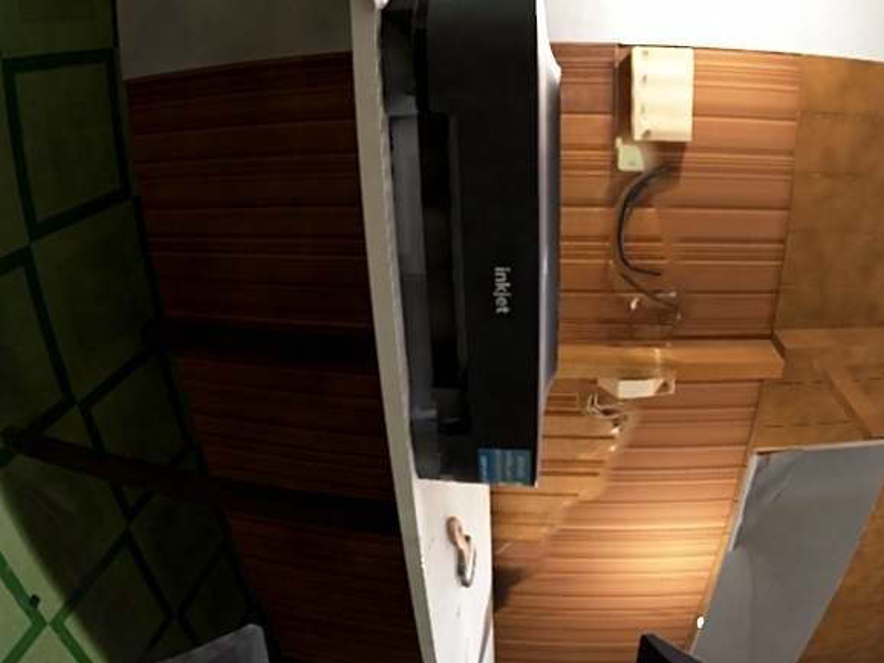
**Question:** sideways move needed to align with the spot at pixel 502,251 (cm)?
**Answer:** Right by 2.5 cm

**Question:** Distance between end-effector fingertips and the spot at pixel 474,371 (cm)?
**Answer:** 34.7 cm

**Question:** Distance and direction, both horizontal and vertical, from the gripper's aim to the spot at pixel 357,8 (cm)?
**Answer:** Left by 7.7 cm, up by 25.0 cm

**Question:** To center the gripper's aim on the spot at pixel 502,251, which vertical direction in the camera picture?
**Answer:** Up

